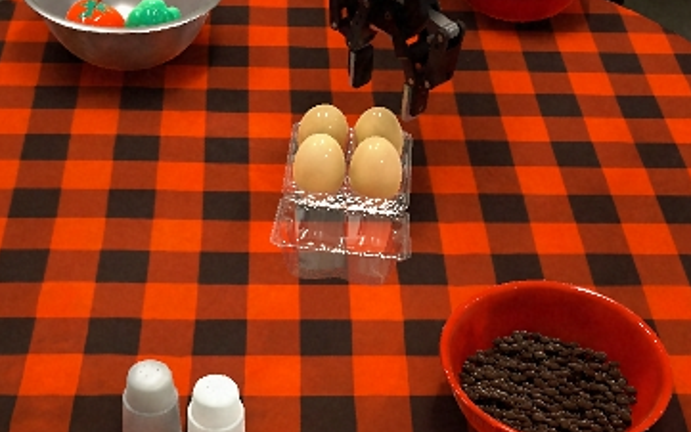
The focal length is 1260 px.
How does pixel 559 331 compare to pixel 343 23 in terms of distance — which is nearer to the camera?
pixel 559 331

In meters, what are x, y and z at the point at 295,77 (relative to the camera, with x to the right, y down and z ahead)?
(-0.049, -0.137, 1.248)

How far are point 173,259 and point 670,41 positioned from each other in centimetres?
62.4

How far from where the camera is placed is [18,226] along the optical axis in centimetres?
104.5

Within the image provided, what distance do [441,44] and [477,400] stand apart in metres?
0.282

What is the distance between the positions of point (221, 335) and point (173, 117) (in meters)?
0.294

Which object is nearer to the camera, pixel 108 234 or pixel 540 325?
pixel 540 325

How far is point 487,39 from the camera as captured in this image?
4.358 feet

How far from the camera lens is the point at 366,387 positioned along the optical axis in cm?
92.8

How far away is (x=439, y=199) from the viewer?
1109mm

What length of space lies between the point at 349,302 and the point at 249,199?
0.499ft

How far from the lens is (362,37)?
1.068 metres

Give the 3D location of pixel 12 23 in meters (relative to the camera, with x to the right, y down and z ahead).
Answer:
(-0.341, -0.197, 1.293)

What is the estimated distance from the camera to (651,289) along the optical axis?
3.391 feet

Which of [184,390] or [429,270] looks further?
[429,270]

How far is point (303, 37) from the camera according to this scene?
1.308 meters

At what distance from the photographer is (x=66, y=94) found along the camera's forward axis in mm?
1199
